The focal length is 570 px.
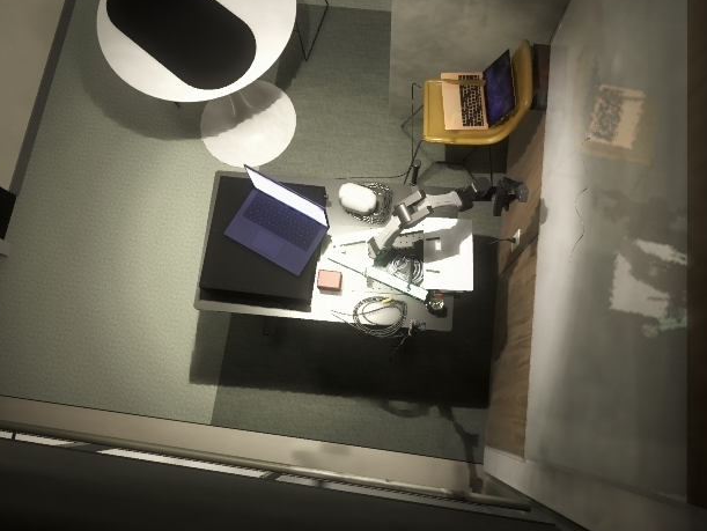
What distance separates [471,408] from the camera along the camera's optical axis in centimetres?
314.6

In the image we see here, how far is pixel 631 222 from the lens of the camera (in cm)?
147.4

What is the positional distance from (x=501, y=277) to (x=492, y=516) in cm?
164.2

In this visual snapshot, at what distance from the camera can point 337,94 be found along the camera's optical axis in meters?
3.641

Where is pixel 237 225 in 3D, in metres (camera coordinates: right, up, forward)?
(-0.464, 0.162, 2.299)

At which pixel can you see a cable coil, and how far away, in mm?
(376,331), 2301 mm

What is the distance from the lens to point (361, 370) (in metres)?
3.221

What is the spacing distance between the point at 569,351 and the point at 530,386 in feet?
1.580

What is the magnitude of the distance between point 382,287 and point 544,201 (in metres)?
0.778

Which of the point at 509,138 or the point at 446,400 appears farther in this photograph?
the point at 509,138

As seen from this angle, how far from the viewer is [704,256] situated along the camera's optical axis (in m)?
1.105

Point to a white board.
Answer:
(440, 268)

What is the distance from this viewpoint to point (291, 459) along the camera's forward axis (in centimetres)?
312.2

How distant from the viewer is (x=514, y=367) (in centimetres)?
261.0

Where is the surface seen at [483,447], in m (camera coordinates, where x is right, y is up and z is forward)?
(0.697, -0.978, 3.096)

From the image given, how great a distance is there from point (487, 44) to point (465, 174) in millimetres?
870

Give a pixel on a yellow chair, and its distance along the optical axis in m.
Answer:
(433,116), 2.771 m

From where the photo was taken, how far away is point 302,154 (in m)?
3.552

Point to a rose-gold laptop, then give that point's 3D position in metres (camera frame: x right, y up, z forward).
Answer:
(464, 100), at (0.536, 0.799, 2.769)

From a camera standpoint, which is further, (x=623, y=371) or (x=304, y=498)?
(x=304, y=498)

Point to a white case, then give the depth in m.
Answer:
[351,199], 2.339 m

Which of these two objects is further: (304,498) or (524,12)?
(524,12)
